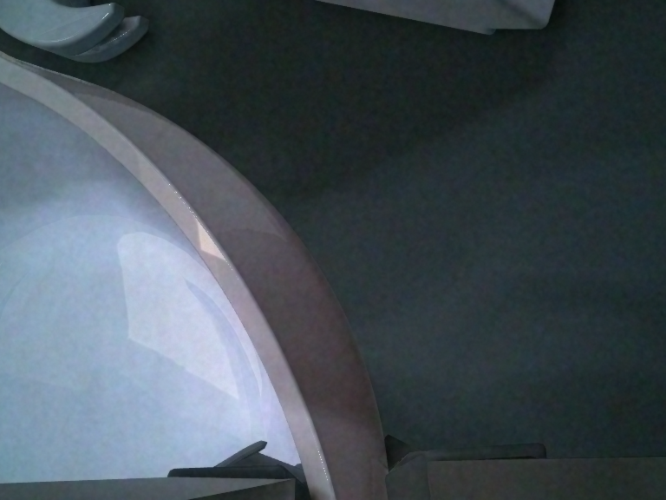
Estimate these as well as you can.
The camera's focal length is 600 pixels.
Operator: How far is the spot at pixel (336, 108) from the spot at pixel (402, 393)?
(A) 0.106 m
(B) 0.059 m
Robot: A
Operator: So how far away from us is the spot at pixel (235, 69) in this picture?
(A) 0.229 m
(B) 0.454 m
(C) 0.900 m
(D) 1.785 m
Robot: A
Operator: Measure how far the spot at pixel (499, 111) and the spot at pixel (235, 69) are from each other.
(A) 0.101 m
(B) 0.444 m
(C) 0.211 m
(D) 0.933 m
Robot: A
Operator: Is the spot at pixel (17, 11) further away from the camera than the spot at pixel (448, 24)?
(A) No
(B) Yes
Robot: B
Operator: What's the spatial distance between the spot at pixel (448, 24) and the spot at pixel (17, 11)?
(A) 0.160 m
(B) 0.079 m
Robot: A
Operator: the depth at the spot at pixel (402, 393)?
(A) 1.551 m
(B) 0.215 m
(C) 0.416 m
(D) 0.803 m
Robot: B
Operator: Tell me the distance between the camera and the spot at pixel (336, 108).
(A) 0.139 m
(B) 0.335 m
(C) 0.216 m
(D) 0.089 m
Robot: C
